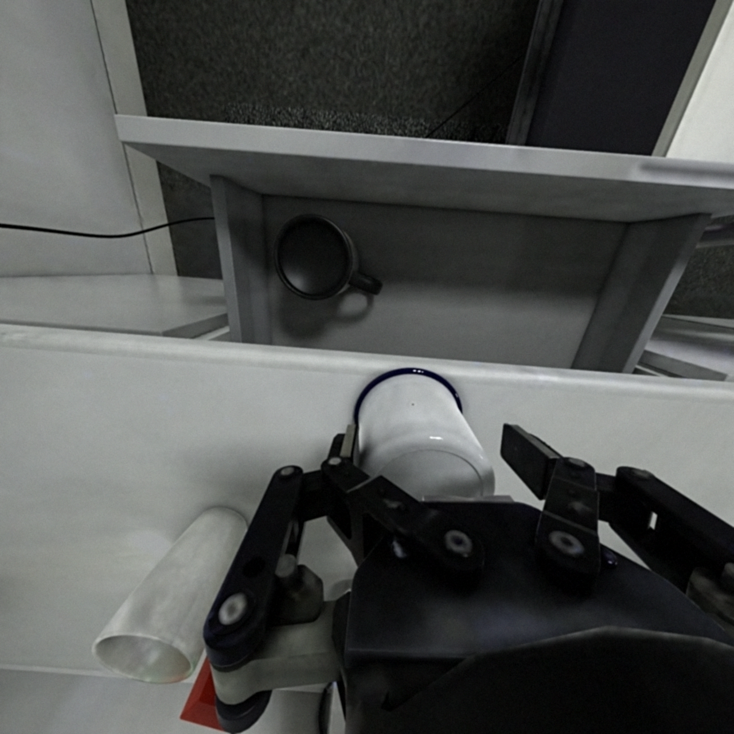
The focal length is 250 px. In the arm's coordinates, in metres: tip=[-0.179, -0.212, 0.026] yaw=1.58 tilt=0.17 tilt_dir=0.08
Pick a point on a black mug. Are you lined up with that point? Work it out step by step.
Black mug: at (330, 265)
Where the gripper would land: (414, 394)
Error right in the image ≈ -0.081 m
Error up in the image ≈ 0.104 m
Image right, in the arm's axes = (cos(yaw), sin(yaw)) = (cos(1.58), sin(1.58)) = (-0.009, 1.000)
Image up, in the arm's axes = (-sin(yaw), cos(yaw)) = (-1.000, -0.009)
Move = error right × image right + error up × image up = -0.081 × (-0.009, 1.000) + 0.104 × (-1.000, -0.009) = (-0.103, -0.082) m
Goal = tip + move = (-0.179, -0.212) + (-0.103, -0.082) = (-0.282, -0.294) m
Distance to move = √((-0.103)² + (-0.082)²) = 0.132 m
Lined up (within 0.02 m)? 0.132 ≥ 0.02, so no
